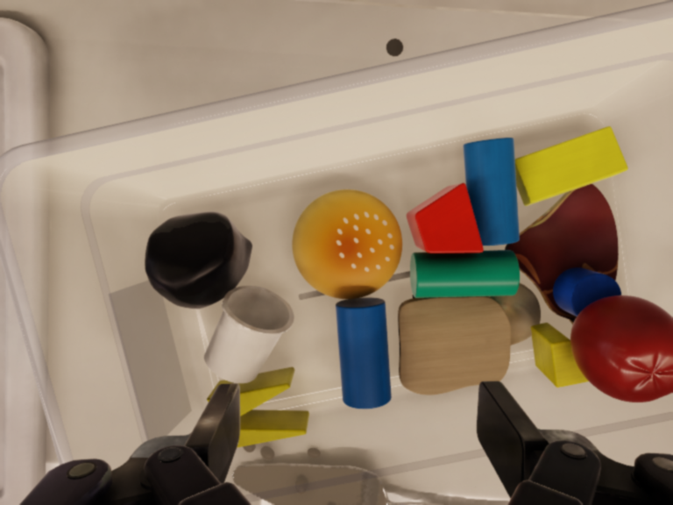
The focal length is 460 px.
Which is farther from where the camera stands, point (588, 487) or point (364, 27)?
point (364, 27)

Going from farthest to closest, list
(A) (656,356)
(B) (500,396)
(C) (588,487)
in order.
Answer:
1. (A) (656,356)
2. (B) (500,396)
3. (C) (588,487)

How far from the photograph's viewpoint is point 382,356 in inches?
10.92

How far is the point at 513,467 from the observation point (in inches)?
4.95

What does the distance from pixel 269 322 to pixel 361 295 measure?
0.203 feet

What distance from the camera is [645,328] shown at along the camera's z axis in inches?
8.93

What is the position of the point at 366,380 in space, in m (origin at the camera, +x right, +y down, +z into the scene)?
(0.018, 0.075, 0.274)

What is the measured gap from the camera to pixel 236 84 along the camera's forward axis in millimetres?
292

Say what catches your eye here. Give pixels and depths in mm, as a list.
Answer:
- toy yellow plank (587, 167): 274 mm
- toy tomato (639, 340): 225 mm
- black rounded toy (180, 273): 243 mm
- toy bun (364, 252): 280 mm
- blue toy cylinder (374, 380): 275 mm

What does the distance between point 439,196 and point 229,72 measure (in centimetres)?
15.2

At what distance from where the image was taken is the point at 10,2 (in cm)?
28.9

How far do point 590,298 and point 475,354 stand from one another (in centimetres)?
7.5

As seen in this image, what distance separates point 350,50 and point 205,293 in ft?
0.56

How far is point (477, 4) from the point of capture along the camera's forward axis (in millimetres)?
279

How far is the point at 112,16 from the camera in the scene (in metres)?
0.29

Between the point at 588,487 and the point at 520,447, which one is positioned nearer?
the point at 588,487

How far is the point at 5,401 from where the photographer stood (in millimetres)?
305

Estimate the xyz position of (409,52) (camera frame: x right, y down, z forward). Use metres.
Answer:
(0.046, -0.125, 0.289)
